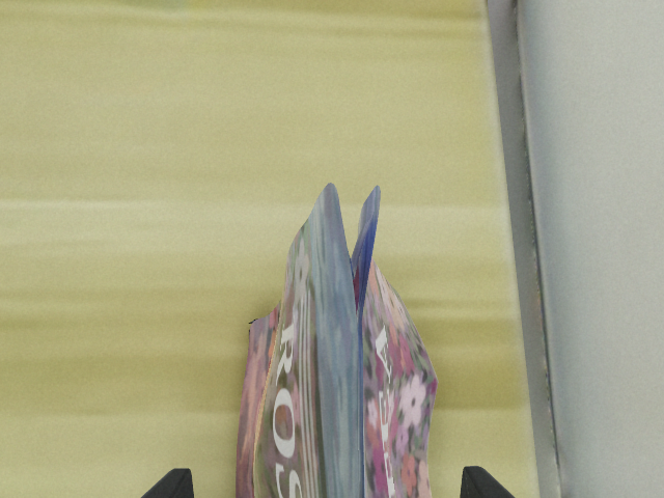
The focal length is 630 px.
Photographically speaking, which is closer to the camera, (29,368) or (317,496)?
(317,496)

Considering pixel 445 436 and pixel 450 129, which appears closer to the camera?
pixel 445 436

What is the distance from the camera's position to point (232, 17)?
1.022 feet

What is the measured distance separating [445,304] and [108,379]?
14.4cm

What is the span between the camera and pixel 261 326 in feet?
0.84

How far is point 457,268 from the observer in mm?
283

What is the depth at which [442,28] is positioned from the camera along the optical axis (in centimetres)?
32.0

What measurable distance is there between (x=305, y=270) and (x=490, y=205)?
0.16 meters

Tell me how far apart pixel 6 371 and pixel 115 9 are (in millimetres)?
174

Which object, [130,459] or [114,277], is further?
[114,277]

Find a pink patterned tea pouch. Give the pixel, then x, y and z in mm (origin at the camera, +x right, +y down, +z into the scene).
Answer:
[327, 355], at (-1, 23, 140)

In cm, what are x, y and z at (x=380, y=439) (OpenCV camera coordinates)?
(1.2, 4.8, 15.8)

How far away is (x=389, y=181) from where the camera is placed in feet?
0.96

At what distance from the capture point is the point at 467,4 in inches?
12.82

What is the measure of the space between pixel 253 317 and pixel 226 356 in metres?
0.02

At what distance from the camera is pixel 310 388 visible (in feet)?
0.49

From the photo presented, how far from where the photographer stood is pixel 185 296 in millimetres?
269

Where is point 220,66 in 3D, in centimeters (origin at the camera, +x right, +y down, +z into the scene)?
(-5.3, -8.7, 30.3)
